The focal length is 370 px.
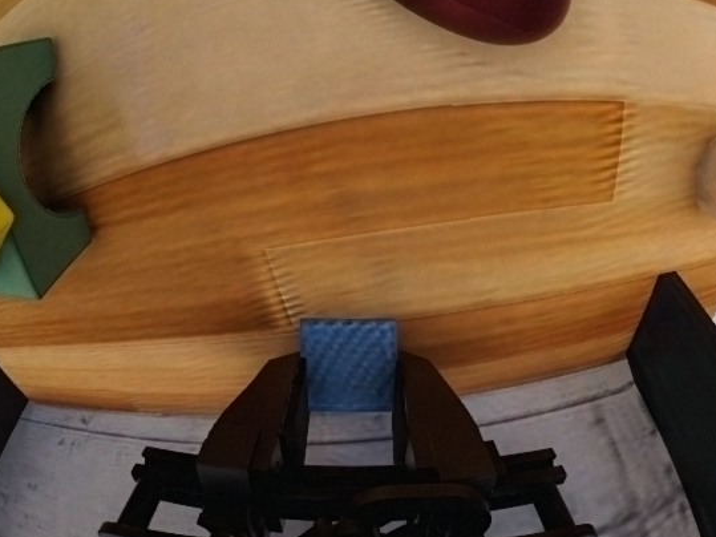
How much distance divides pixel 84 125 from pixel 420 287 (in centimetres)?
10.3

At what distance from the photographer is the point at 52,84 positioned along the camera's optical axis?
0.210ft

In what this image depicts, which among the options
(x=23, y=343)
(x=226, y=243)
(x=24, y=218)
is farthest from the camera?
(x=23, y=343)

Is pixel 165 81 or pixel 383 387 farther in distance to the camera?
pixel 383 387

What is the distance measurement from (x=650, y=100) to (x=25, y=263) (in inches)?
6.30

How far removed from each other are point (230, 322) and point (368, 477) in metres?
0.065

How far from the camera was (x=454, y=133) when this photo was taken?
0.078 metres

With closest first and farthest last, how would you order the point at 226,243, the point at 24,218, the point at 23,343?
the point at 24,218 → the point at 226,243 → the point at 23,343

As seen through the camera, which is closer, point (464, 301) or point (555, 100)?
point (555, 100)

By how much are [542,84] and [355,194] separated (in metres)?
0.052

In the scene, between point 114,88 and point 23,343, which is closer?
point 114,88

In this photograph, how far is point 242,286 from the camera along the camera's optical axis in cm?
10.3

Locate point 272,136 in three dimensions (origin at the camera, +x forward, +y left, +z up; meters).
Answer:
(0.078, 0.019, 0.030)

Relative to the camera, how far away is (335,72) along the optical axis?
2.74 inches

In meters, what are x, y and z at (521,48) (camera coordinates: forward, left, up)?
(0.065, -0.036, 0.048)

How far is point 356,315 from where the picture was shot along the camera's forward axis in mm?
109

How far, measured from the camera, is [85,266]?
3.85 inches

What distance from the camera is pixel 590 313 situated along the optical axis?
0.364 ft

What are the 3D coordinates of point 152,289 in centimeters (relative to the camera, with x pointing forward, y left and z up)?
(10.3, 6.5, -0.6)

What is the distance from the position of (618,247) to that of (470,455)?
3.12 inches

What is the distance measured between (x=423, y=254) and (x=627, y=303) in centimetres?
8.4

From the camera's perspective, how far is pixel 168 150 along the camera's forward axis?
78mm

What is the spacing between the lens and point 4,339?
0.405ft
